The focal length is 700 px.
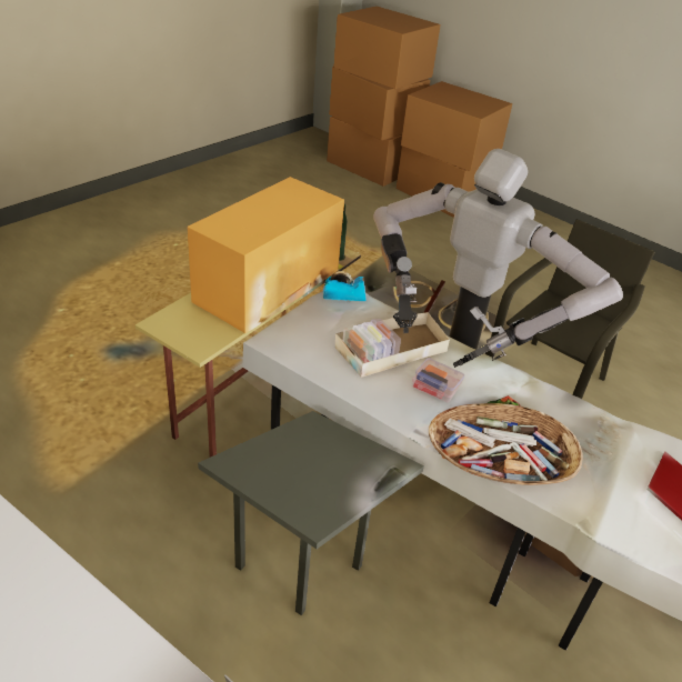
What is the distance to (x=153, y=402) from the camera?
11.263ft

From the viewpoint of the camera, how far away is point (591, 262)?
243.8cm

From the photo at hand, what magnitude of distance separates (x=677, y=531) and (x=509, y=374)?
0.817 m

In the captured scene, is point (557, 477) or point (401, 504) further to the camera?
point (401, 504)

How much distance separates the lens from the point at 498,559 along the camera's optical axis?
2.889 meters

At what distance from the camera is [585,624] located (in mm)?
2691

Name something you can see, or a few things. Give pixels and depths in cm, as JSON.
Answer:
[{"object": "dark grey stool", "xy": [314, 489], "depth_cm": 231.1}, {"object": "wicker basket", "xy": [528, 414], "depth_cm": 250.3}, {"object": "packed clear tub", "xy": [452, 380], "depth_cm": 257.0}]

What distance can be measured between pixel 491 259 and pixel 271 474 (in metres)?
1.133

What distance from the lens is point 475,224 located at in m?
2.618

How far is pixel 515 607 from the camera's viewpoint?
2.725 metres

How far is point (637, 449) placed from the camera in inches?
96.92

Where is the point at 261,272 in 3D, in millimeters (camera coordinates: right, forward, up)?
(-305, 2694, 262)

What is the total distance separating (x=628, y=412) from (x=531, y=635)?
1.475 metres

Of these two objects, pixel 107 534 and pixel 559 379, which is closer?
pixel 107 534

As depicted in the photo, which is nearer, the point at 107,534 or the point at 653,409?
the point at 107,534

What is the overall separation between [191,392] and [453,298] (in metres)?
1.754

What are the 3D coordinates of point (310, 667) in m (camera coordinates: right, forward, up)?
(-0.107, 2.475, -1.145)

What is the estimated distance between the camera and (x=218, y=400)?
3.481 metres
